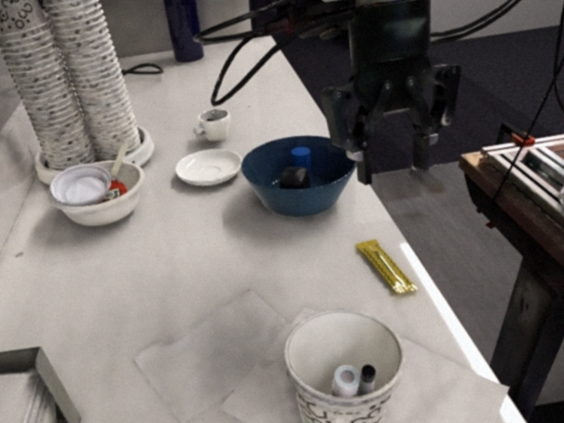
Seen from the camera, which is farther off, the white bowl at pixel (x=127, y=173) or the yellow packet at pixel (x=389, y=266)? the white bowl
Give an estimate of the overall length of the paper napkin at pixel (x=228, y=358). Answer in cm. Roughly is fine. about 16 centimeters
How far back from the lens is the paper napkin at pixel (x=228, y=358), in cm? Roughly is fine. about 53 centimeters
